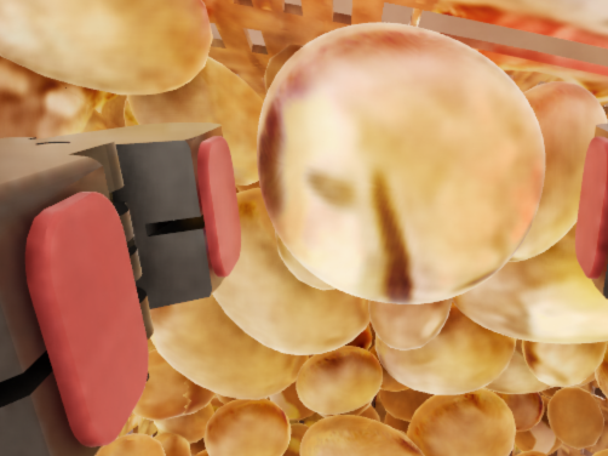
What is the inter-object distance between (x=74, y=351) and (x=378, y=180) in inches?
3.45

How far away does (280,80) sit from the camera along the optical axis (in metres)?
0.157

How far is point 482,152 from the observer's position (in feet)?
0.463

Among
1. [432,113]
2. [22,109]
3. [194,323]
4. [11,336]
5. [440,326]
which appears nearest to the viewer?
[11,336]

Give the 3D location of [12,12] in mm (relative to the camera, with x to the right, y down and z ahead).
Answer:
(-67, -49, 158)

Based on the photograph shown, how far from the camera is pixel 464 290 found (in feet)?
0.527

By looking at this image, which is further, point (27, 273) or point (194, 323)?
point (194, 323)

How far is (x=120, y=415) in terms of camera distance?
0.087 meters

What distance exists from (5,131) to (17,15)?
2.43 inches

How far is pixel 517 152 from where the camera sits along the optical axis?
14.5 centimetres

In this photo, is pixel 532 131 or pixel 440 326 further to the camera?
pixel 440 326

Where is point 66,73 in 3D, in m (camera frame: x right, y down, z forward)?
(-0.061, -0.039, 0.171)

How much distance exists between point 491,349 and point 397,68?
16.9 centimetres

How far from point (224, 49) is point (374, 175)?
0.121 m

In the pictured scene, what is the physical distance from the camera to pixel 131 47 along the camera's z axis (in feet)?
0.550

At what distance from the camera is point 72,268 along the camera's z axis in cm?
7.8

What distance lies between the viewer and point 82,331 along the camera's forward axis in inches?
3.10

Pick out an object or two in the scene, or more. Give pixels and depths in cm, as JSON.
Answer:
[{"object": "potato", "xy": [400, 182], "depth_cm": 14.2}]
